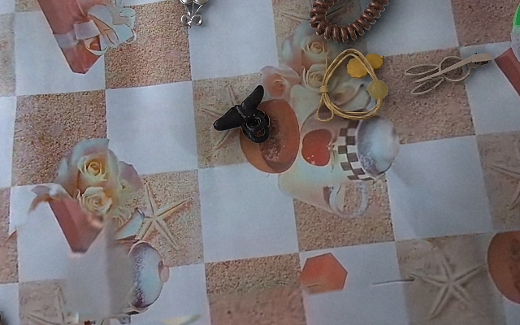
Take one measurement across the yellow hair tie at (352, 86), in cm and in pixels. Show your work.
Real size: about 4.8 cm
Edges: (322, 82), (387, 92)
Size in the image = sqrt((387 - 322)^2 + (92 - 82)^2) = 66 px
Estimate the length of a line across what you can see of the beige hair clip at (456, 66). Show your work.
Real size: about 5.7 cm
Edges: (413, 81), (491, 55)
Size in the image = sqrt((491 - 413)^2 + (81 - 55)^2) = 82 px
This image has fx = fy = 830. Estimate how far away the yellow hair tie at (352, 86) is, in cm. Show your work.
Depth = focal length * real size / size in the image = 830 * 4.8 / 66 = 60.4 cm
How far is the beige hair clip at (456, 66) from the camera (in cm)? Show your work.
Depth = focal length * real size / size in the image = 830 * 5.7 / 82 = 57.7 cm
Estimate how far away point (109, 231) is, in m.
0.584
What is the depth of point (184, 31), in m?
0.623
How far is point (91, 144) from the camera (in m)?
0.599
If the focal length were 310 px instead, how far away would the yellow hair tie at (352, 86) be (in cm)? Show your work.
Depth = focal length * real size / size in the image = 310 * 4.8 / 66 = 22.5 cm
